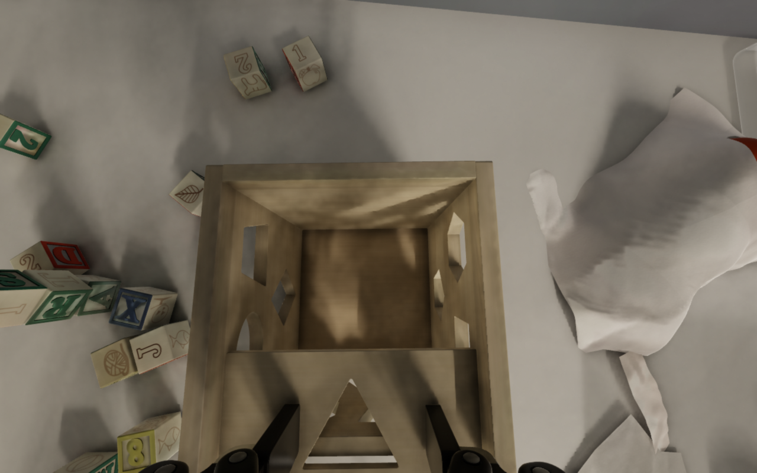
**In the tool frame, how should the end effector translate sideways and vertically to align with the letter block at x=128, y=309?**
20.6 centimetres left, 4.0 centimetres up

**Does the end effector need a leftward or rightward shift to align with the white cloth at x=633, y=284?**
Right

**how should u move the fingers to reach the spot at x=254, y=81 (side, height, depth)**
11.8 centimetres left, 26.3 centimetres up, 10.6 centimetres forward

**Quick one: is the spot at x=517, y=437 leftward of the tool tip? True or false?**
False

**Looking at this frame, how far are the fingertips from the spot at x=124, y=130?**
36.7 centimetres

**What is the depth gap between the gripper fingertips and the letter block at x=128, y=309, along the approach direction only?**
9.5 centimetres

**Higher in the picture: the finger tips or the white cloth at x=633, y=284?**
The white cloth at x=633, y=284

